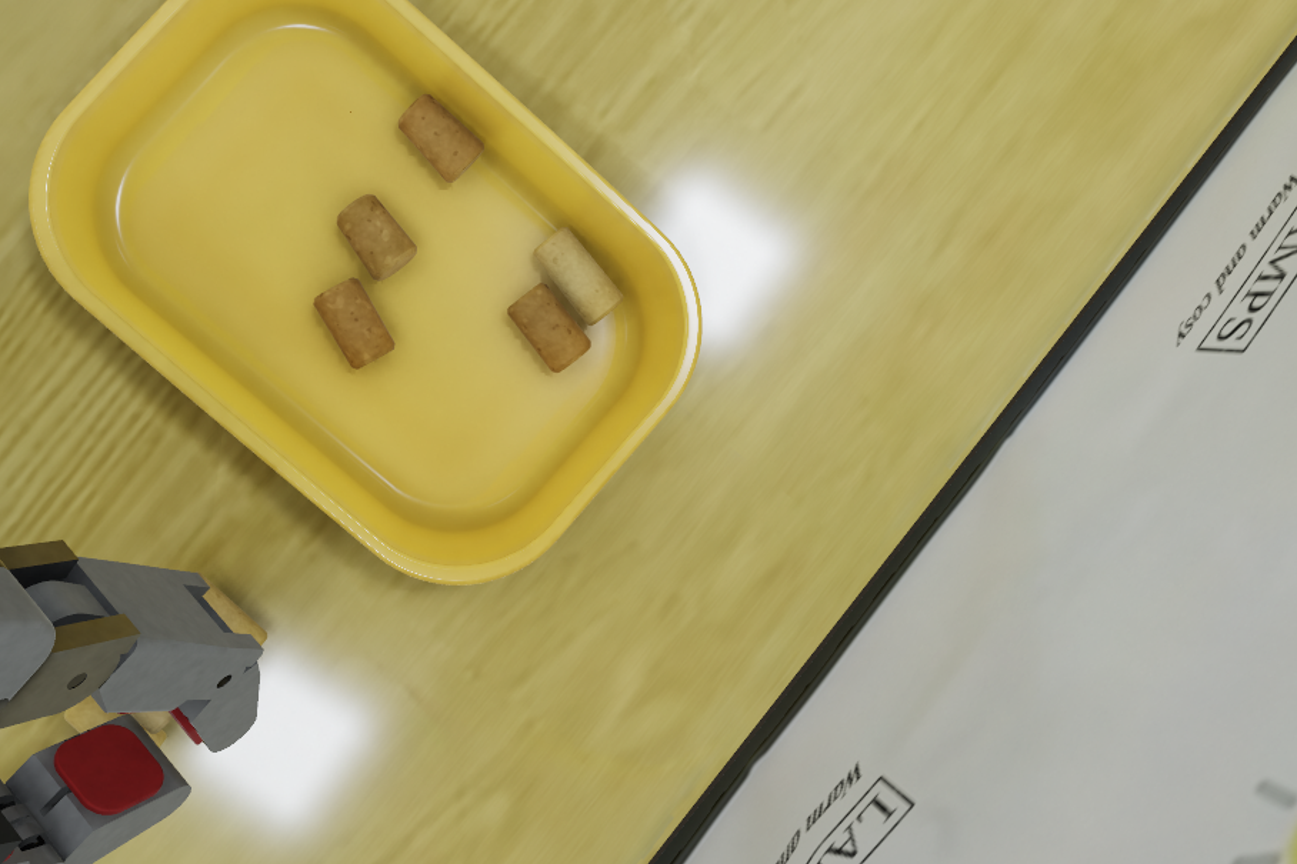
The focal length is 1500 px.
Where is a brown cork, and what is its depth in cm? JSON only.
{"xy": [536, 323], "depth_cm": 62.7}
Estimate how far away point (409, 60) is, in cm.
61.8
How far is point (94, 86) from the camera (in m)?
0.555
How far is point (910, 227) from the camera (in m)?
0.678
